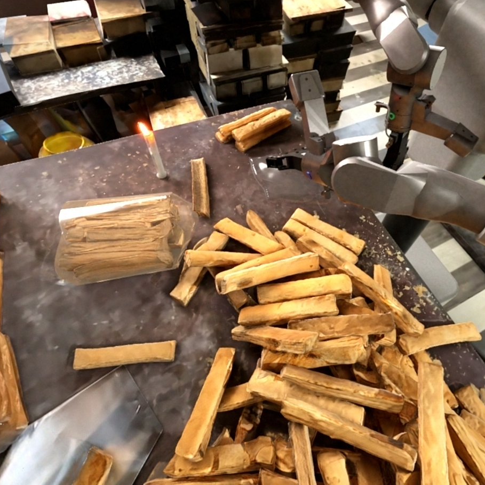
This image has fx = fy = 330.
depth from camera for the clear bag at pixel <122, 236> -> 67.0 cm
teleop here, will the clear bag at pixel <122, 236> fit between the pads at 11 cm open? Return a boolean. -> false
